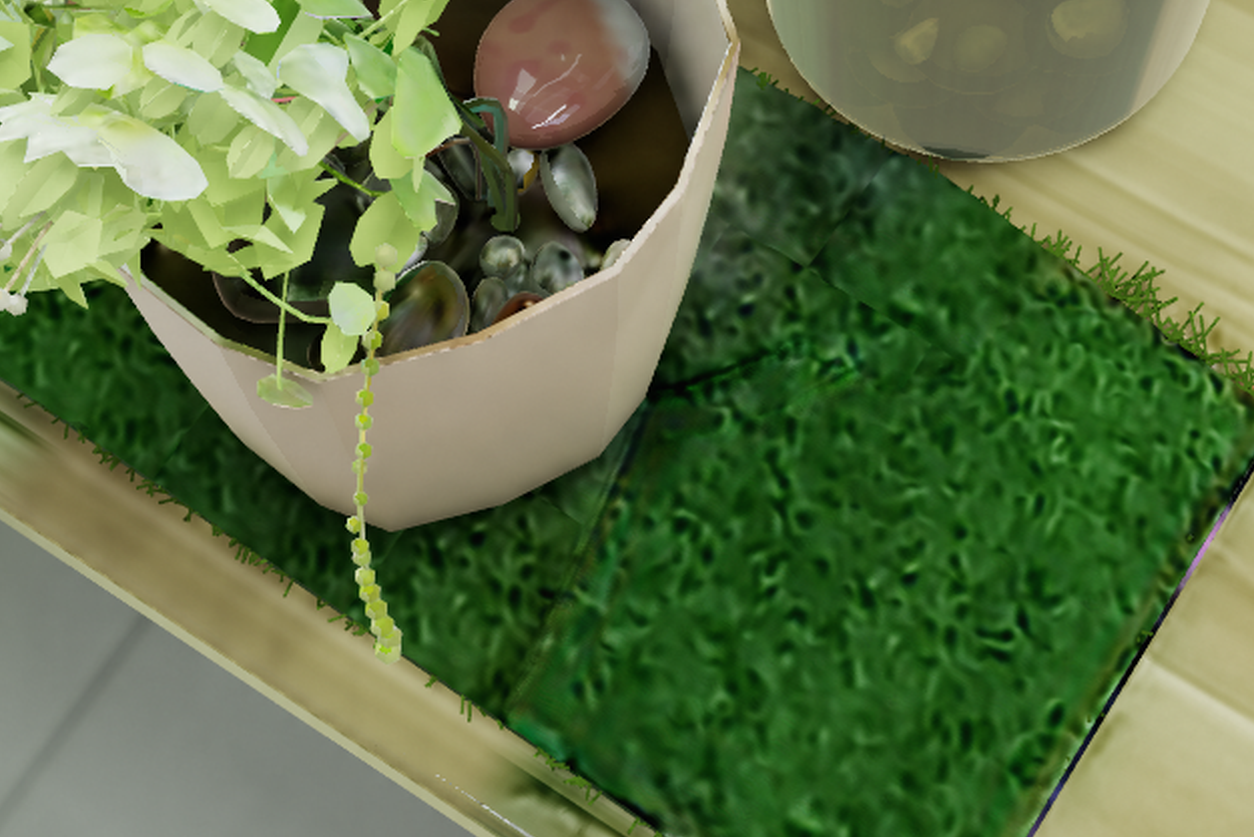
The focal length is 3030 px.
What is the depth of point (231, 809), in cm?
173.6
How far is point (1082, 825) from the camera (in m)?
0.941
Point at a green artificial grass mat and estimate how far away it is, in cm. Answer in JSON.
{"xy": [851, 631], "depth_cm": 97.0}
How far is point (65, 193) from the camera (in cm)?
73.3
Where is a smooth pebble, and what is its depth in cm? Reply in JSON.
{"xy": [590, 59], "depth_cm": 93.4}
